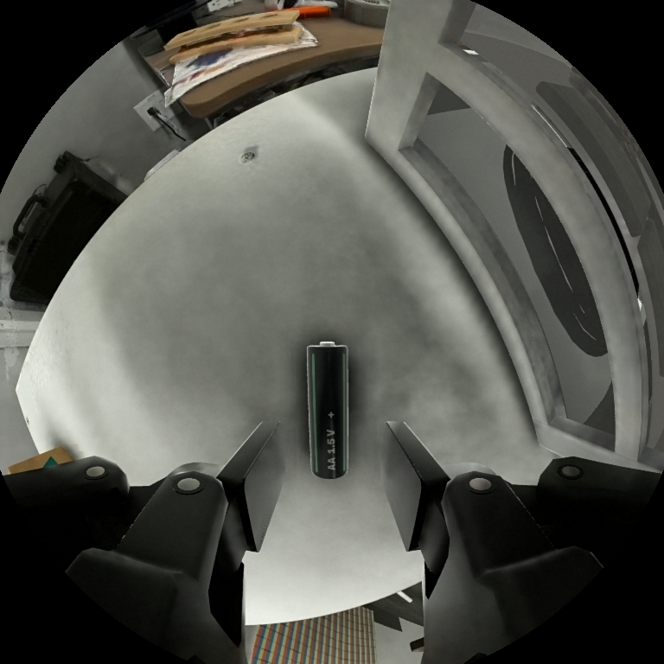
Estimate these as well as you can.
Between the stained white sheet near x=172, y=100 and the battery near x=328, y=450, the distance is 16 in.
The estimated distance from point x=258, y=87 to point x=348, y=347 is 13 in.
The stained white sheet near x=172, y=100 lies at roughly 7 in from the camera.
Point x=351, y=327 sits 4 in from the camera.
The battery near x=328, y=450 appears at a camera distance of 3 in.
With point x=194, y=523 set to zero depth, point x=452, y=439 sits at 3 in.
